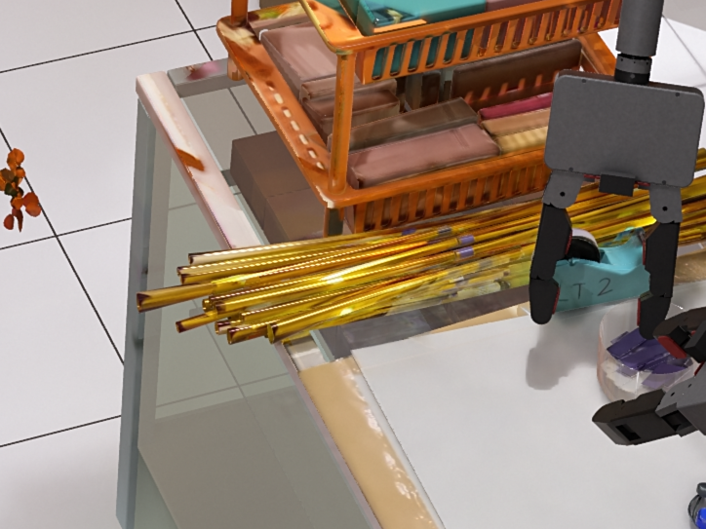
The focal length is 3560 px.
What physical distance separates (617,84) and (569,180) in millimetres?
127

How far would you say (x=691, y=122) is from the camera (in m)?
4.129

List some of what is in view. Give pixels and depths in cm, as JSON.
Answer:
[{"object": "gold roll", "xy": [375, 274], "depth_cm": 429.4}, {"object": "orange plastic rack", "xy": [293, 125], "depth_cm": 441.9}]

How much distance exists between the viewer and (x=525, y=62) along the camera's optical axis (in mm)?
4531

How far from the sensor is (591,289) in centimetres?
433.4

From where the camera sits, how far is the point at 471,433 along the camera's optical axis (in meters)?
4.179

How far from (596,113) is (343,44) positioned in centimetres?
30.7

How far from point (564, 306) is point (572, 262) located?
0.063 metres

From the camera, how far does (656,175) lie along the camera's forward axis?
4.146 metres

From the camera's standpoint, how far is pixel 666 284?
4.176 metres

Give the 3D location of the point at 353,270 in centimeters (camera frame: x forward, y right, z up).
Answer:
(430.1, 0.1, -0.7)

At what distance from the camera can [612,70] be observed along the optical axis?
4544mm

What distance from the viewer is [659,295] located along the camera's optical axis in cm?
418.0

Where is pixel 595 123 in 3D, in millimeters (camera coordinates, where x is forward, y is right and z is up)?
(4137, 282, 165)

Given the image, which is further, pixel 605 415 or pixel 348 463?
pixel 348 463

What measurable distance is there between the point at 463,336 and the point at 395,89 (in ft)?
1.231

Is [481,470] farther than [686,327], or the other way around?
[481,470]
